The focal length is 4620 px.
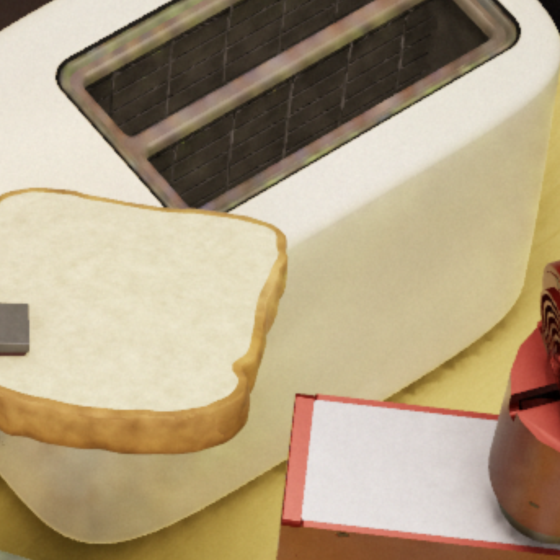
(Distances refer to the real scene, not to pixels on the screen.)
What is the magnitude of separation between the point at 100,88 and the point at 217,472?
149 millimetres

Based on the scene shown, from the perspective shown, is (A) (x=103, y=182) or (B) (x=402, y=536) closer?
(B) (x=402, y=536)

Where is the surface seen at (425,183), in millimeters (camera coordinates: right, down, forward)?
(51, -34, 1612)

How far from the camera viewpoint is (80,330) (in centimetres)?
147.7

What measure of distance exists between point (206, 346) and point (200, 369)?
12 mm

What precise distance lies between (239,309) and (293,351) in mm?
152

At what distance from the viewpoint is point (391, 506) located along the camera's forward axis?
4.599ft

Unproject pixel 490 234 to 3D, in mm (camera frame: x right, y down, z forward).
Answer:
(76, -17, 1676)

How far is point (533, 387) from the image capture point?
4.305 feet

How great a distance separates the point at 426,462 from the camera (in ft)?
4.617

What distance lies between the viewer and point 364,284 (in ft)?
5.373

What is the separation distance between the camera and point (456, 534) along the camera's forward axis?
1400 millimetres

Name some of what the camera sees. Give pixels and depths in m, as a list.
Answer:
- bread slice (123,346): 1.471 m

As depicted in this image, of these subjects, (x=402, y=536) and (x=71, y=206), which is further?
(x=71, y=206)

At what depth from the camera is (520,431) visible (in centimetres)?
131.7

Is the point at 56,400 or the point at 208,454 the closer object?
the point at 56,400

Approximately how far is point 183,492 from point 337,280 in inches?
4.13

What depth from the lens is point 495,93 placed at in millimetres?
1618
